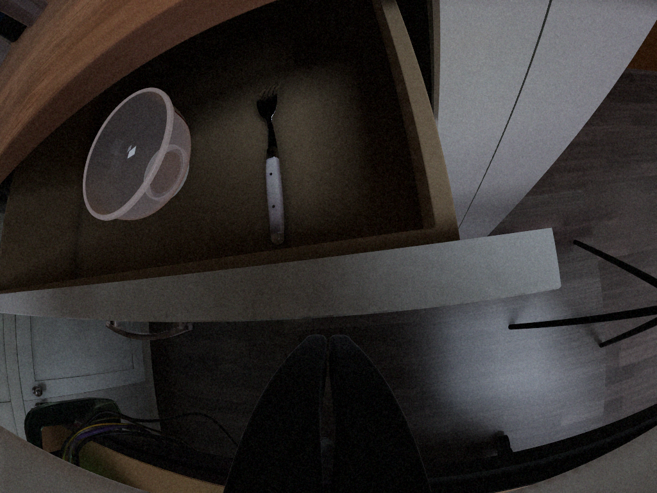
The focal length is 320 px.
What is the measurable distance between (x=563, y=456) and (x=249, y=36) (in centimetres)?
59.9

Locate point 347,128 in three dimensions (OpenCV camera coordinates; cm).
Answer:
(1.9, -11.9, 30.5)

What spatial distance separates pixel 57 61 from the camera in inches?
6.52

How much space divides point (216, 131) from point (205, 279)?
0.984 feet

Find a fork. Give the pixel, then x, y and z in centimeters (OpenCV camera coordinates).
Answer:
(272, 169), at (-5.6, -7.6, 30.7)

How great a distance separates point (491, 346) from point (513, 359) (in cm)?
8.5

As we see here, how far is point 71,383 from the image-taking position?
0.724 meters

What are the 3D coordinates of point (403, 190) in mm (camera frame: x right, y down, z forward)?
(68, -51, 279)

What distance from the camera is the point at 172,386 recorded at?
111.7 cm

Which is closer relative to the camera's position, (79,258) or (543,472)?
(543,472)

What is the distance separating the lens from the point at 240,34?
383 millimetres

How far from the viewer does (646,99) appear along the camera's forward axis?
2.403 ft

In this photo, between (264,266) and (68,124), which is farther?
(68,124)

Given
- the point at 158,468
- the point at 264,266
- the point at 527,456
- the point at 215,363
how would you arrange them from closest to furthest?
the point at 264,266 < the point at 527,456 < the point at 158,468 < the point at 215,363

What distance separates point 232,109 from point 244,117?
26mm

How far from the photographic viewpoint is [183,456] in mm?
267

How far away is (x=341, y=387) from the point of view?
0.084 m

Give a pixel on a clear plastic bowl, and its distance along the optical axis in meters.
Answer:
(147, 140), 0.364 meters

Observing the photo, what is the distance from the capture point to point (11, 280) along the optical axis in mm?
289
